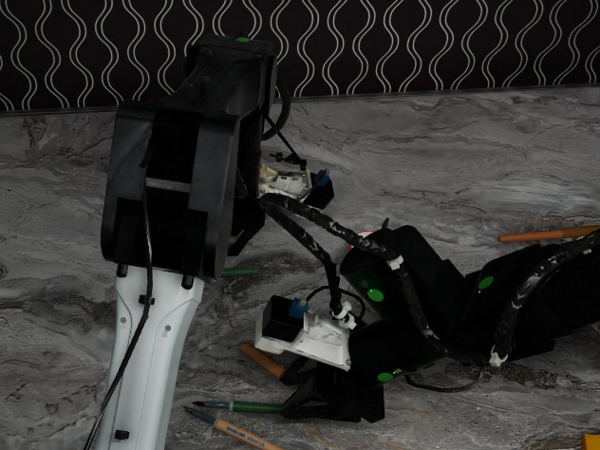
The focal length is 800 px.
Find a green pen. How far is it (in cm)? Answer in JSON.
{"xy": [237, 406], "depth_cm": 83.8}
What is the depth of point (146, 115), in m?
0.594
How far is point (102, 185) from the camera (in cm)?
106.6
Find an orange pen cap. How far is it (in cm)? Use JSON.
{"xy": [250, 348], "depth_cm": 88.3}
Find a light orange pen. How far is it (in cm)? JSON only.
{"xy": [220, 422], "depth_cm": 82.4}
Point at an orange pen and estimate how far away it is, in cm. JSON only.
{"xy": [517, 238], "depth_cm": 100.1}
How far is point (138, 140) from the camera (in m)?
0.596
